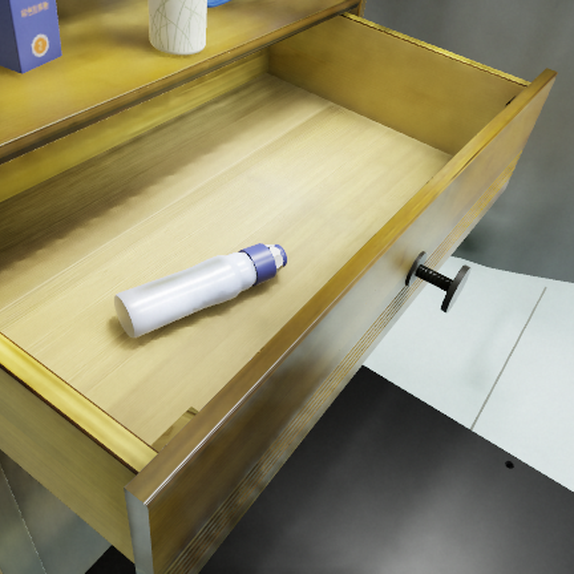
Please check if the bottle near (x=181, y=296)'s width goes beyond 21 millimeters. Reply YES or NO. -> YES
How long would the bottle near (x=181, y=296) be if I held it up to a ruler? -> about 108 millimeters
